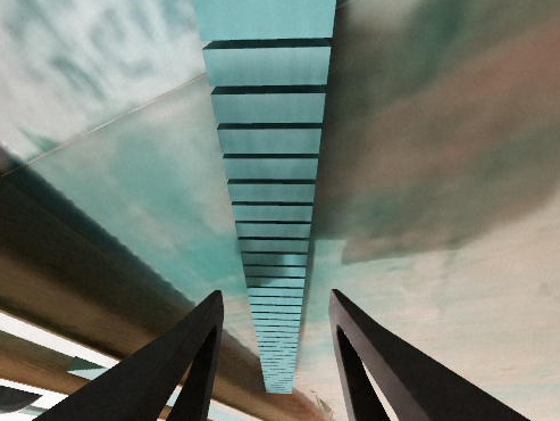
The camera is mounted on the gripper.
Looking at this photo, what's the depth of the narrow teal grooved strip at [275, 108]?
[A] 61 millimetres
[B] 28 millimetres
=> A
What is the distance between the narrow teal grooved strip at [275, 108] and point [187, 102], measured point to point?
[A] 19 millimetres
[B] 32 millimetres
=> B
If I'm looking through this camera, how far away is point [187, 102]?
[A] 37 millimetres
[B] 77 millimetres
[C] 54 millimetres
=> B
Point [31, 184] is how far from point [226, 3]?
[A] 107 millimetres
[B] 56 millimetres
=> A
Which of point [13, 91] or point [375, 278] is the shorter distance from the camera?
[A] point [375, 278]
[B] point [13, 91]
=> B
Where along the depth axis is point [226, 3], counting from the camera?
[A] 219 millimetres
[B] 50 millimetres
[C] 24 millimetres
[D] 104 millimetres
=> B
Ranking point [339, 52] and point [31, 184] by distance from the camera, which comes out farther?
[A] point [339, 52]
[B] point [31, 184]
=> B
Give me the direct distance from point [339, 52] to point [375, 278].
[A] 56 millimetres
[B] 107 millimetres
[C] 15 millimetres
[D] 29 millimetres
=> B
